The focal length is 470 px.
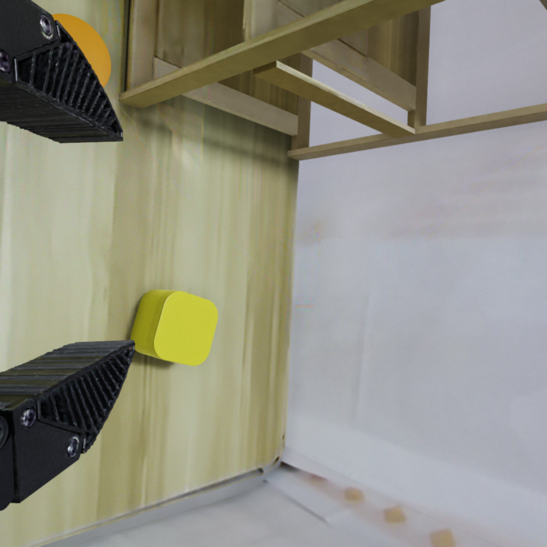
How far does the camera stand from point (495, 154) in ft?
1.301

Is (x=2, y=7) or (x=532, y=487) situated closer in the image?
(x=2, y=7)

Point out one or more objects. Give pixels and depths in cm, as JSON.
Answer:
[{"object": "yellow square container", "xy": [138, 334], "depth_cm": 37.5}, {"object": "wooden shelf rack", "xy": [368, 47], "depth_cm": 36.9}]

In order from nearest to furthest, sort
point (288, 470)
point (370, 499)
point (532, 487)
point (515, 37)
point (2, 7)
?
point (2, 7) → point (532, 487) → point (515, 37) → point (370, 499) → point (288, 470)

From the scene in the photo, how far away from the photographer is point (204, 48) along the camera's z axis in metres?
0.418

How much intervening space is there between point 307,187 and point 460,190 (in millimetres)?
192

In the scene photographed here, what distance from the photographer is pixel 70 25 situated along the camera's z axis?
1.023ft

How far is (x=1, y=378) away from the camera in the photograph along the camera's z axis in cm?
14.0

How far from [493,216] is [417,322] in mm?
112

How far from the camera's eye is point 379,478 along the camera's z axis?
1.484 ft

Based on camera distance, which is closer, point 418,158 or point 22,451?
point 22,451

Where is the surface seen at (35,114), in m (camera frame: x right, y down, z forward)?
(-0.072, -0.048, 0.143)

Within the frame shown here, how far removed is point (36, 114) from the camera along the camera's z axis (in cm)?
14.3

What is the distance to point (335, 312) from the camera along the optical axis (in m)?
0.498

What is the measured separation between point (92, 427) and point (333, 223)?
400 millimetres

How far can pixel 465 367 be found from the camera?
0.400 m

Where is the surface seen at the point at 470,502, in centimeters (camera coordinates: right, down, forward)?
(16.6, 19.3, 39.6)

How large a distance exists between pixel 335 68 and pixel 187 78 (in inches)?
4.22
